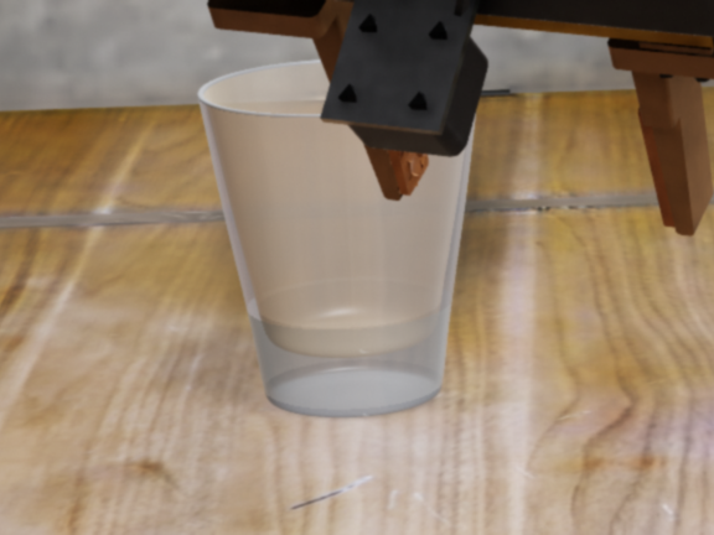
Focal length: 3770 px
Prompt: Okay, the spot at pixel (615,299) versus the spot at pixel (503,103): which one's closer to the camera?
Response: The spot at pixel (615,299)

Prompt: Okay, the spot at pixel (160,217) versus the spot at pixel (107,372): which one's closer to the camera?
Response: The spot at pixel (107,372)

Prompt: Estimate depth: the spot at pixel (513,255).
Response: 144 cm

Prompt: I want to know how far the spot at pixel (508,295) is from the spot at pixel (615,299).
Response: 4 cm

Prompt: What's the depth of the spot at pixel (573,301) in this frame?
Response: 137 cm

